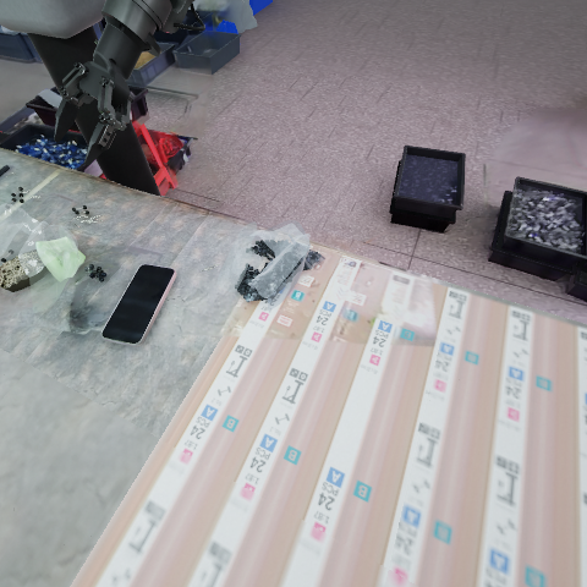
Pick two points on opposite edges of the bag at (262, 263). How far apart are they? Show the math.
True size ≈ 16.4 cm
Edge pixels: (237, 289), (300, 226)
Size in the image = √((300 - 237)² + (289 - 226)²) = 89 px
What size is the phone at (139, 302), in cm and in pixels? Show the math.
True size ≈ 16.2 cm
Edge pixels: (119, 343), (158, 265)
Size in the image = √((158 - 119)² + (343 - 265)²) = 87 px
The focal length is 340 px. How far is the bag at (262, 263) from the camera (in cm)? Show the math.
Depth = focal length × true size / size in the image = 340 × 16.4 / 89 = 62.7 cm
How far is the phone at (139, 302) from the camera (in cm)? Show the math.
Depth = focal length × true size / size in the image = 340 × 16.2 / 87 = 63.3 cm
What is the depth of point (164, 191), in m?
1.959
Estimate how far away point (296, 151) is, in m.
2.135
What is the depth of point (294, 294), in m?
0.595
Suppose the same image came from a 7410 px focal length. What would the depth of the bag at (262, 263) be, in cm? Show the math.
Depth = focal length × true size / size in the image = 7410 × 16.4 / 89 = 1365.4 cm
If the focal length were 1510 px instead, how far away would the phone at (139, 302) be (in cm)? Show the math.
Depth = focal length × true size / size in the image = 1510 × 16.2 / 87 = 281.2 cm
